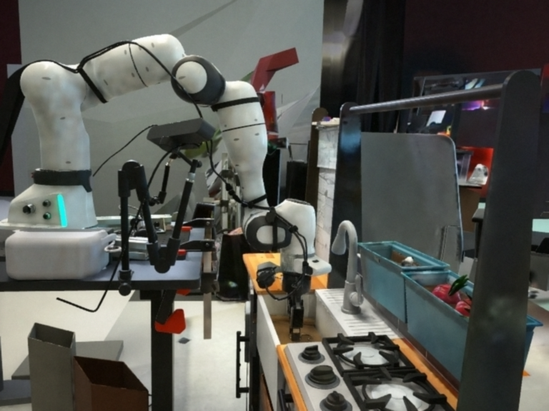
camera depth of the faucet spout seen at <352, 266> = 113 cm.
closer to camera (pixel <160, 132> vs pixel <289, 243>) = Pixel <160, 132>.
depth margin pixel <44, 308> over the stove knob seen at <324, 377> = 184 cm.
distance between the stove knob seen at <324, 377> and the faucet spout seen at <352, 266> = 39 cm.
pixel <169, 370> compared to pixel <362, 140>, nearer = Pixel <169, 370>.
